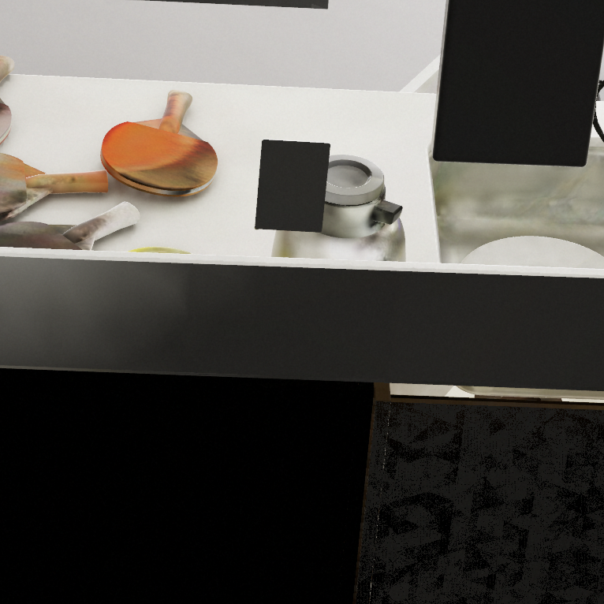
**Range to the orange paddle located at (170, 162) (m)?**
I'd estimate 3.18 meters.

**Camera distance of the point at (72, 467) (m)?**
Looks like 2.99 meters.

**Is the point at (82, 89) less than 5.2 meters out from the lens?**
yes

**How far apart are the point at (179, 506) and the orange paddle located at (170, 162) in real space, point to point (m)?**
I get 0.46 meters.

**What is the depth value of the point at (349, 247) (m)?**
2.86 meters or so.

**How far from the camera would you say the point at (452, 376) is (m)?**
Estimated at 2.88 meters.

